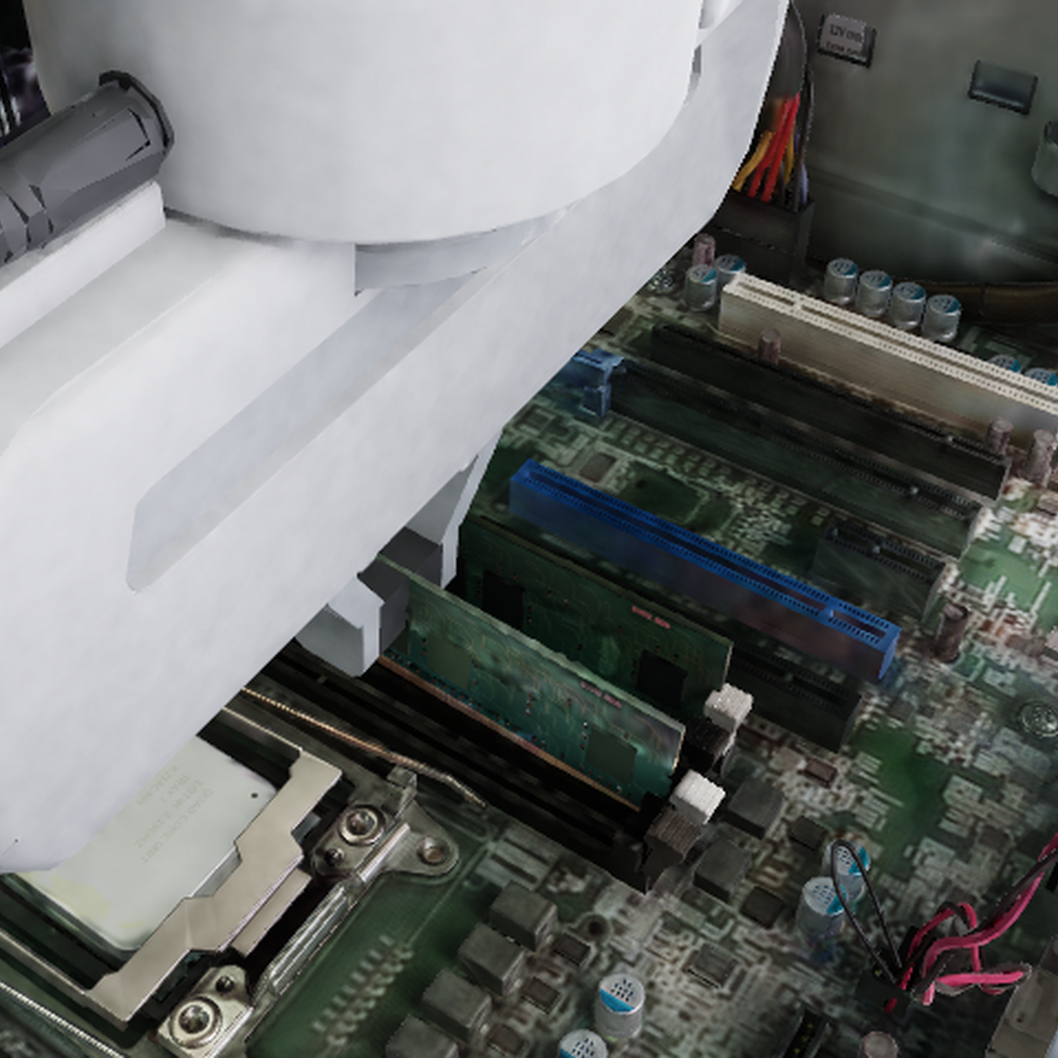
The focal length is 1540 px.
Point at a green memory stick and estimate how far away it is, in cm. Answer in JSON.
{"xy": [541, 684], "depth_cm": 27.9}
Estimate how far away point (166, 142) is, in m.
0.175
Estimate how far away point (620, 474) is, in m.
0.353
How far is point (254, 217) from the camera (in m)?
0.179
